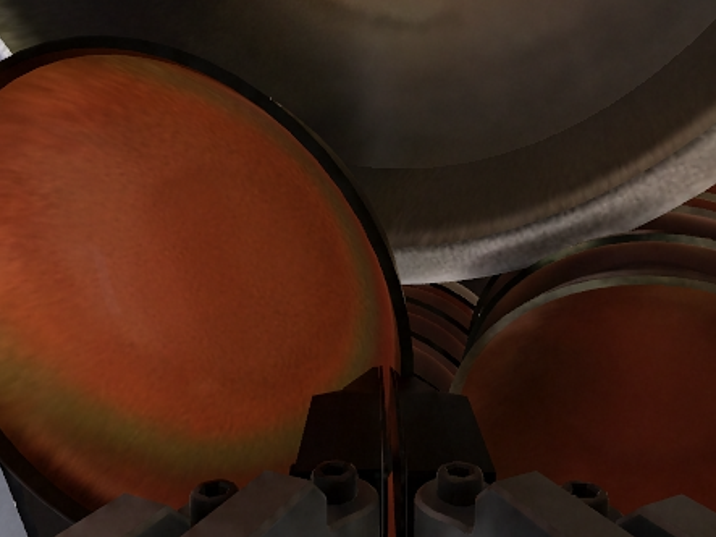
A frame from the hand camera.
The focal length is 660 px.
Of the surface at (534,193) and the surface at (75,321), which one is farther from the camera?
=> surface at (534,193)
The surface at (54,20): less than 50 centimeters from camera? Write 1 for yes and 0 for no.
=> 1
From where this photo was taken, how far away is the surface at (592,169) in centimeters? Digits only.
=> 21.9
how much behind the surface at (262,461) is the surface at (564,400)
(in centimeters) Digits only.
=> 7.0
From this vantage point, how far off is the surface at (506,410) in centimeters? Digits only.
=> 23.8
